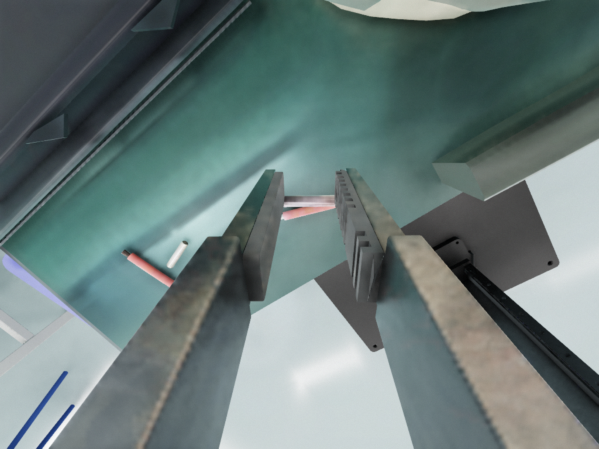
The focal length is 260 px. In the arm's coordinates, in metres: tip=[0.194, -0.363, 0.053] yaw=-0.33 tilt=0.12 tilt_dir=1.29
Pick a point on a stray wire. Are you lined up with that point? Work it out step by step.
Stray wire: at (151, 270)
Where the gripper would land: (310, 166)
Gap right in the image ≈ -0.102 m
Gap up in the image ≈ -0.063 m
Image right, in the arm's axes = (cos(yaw), sin(yaw)) = (cos(-0.33), sin(-0.33)) = (0.946, -0.324)
Image up, in the arm's axes = (-sin(yaw), cos(yaw)) = (0.324, 0.946)
Move = gap right * image right + gap up * image up = -0.102 * (0.946, -0.324) + (-0.063) * (0.324, 0.946) = (-0.117, -0.027) m
Goal = tip + move = (0.194, -0.363) + (-0.117, -0.027) = (0.077, -0.390) m
Length of the move = sqrt((-0.117)^2 + (-0.027)^2) = 0.120 m
Lined up (within 0.02 m)? 0.120 >= 0.02, so no
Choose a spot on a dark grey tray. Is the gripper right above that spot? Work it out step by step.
Dark grey tray: at (97, 122)
Where the gripper would land: (310, 166)
Gap right in the image ≈ -0.089 m
Gap up in the image ≈ 0.025 m
Image right, in the arm's axes = (cos(yaw), sin(yaw)) = (cos(-0.33), sin(-0.33)) = (0.946, -0.324)
Image up, in the arm's axes = (-sin(yaw), cos(yaw)) = (0.324, 0.946)
Move = gap right * image right + gap up * image up = -0.089 * (0.946, -0.324) + 0.025 * (0.324, 0.946) = (-0.076, 0.052) m
Goal = tip + move = (0.194, -0.363) + (-0.076, 0.052) = (0.118, -0.311) m
Length of the move = sqrt((-0.076)^2 + 0.052^2) = 0.092 m
Lined up (within 0.02 m)? 0.092 >= 0.02, so no
